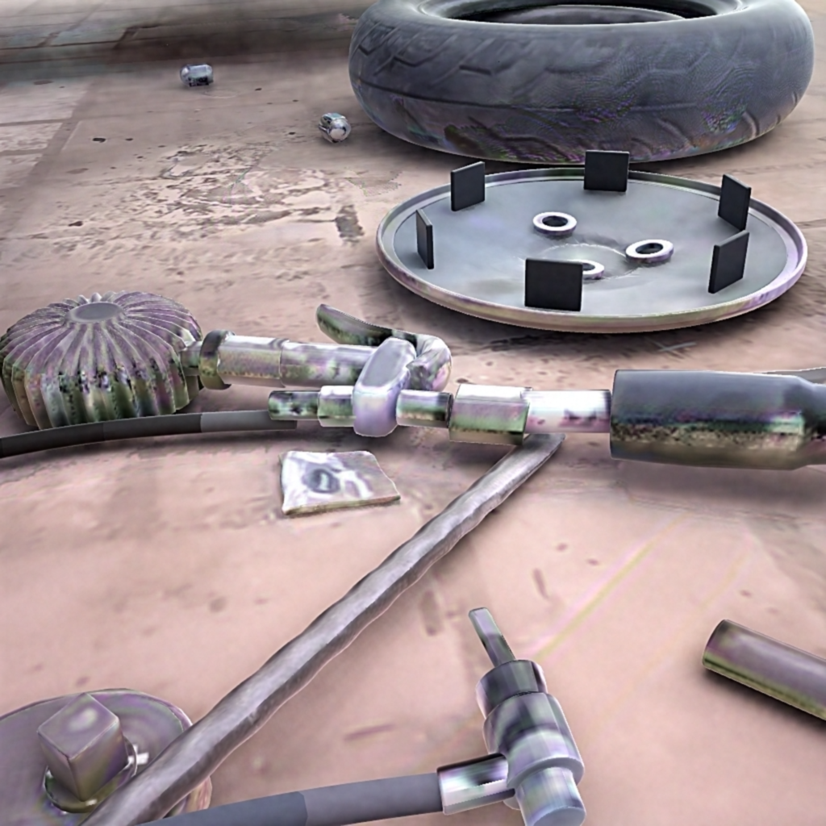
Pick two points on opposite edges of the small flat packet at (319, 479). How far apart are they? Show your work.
Physical size ≈ 3.5 cm
Opposite edges: (280, 484), (383, 471)
Size in pixels = √((383 - 280)² + (484 - 471)²) = 104 px
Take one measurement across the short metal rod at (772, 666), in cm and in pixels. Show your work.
Physical size ≈ 1.4 cm
Opposite edges: (761, 691), (783, 642)
Size in pixels = √((783 - 761)² + (691 - 642)²) = 54 px
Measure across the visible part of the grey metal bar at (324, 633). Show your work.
Physical size ≈ 1.0 cm
Opposite edges: (313, 620), (341, 652)
Size in pixels = √((341 - 313)² + (652 - 620)²) = 43 px
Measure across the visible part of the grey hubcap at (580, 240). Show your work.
Physical size ≈ 20.9 cm
Opposite edges: (376, 233), (807, 249)
Size in pixels = √((807 - 376)² + (249 - 233)²) = 431 px
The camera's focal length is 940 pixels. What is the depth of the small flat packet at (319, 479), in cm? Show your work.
Distance = focal length × physical size / size in pixels = 940 × 3.5 / 104 = 31.6 cm
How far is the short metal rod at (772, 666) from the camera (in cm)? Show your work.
Distance = focal length × physical size / size in pixels = 940 × 1.4 / 54 = 24.4 cm
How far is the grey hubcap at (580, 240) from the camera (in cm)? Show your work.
Distance = focal length × physical size / size in pixels = 940 × 20.9 / 431 = 45.6 cm
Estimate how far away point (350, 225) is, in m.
0.54
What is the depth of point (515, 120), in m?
0.58
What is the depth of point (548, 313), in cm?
38.1
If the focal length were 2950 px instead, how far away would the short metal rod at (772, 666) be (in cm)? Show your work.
Distance = focal length × physical size / size in pixels = 2950 × 1.4 / 54 = 76.5 cm
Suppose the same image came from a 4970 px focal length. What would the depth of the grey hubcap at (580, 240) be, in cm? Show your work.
Distance = focal length × physical size / size in pixels = 4970 × 20.9 / 431 = 241.0 cm
